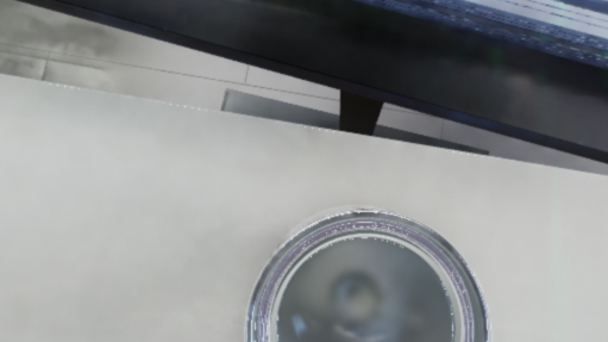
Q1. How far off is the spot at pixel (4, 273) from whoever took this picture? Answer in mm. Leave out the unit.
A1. 285

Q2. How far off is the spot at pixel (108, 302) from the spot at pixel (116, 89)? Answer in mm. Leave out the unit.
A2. 997

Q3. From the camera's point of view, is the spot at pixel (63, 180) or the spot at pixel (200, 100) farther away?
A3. spot at pixel (200, 100)

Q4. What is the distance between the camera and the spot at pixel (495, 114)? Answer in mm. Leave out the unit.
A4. 323

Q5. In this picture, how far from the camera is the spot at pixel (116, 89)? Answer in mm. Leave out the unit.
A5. 1189

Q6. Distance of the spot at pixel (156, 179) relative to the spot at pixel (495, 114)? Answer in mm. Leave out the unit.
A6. 212

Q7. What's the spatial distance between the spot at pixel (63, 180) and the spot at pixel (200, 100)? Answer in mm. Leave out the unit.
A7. 906

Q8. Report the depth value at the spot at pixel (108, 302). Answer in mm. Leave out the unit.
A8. 280

